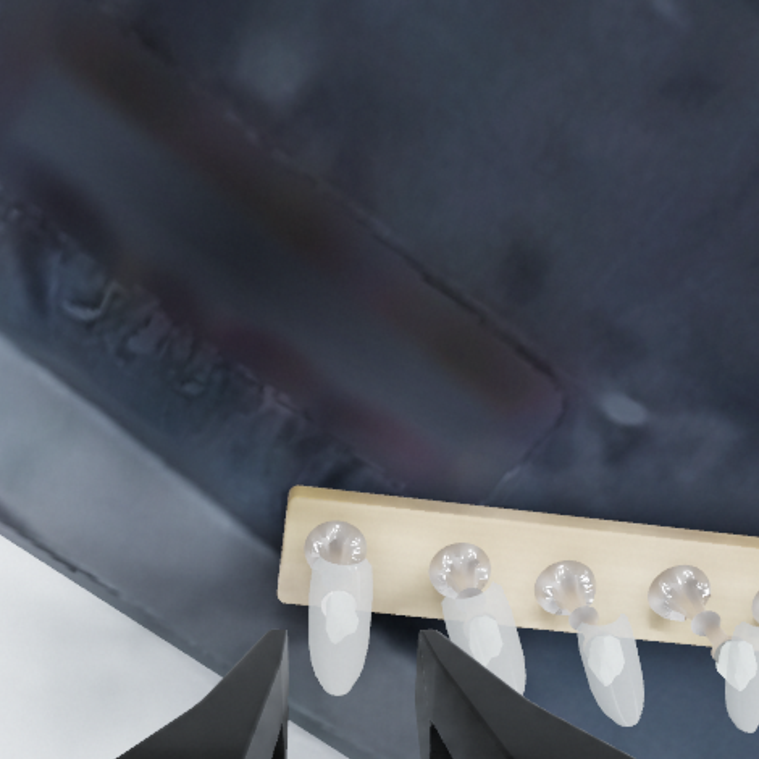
If I want the jaws centered on point x=20, y=407 vertically in the wrist view, how far up or down do I go? Use mm. -> About 30 millimeters up.
Which way is point x=2, y=201 from the gripper, left or right? -> For point x=2, y=201, it's left.
Need the left-right offset of point x=20, y=407 wrt the fingertips. Use mm. -> For point x=20, y=407: 64 millimeters to the left.
tcp to point x=20, y=407 along the approach axis, how far
Use mm. -> 39 millimeters.
Is the gripper going to be short of point x=2, y=201 even after moving 20 millimeters in the direction it points? Return a boolean. -> True
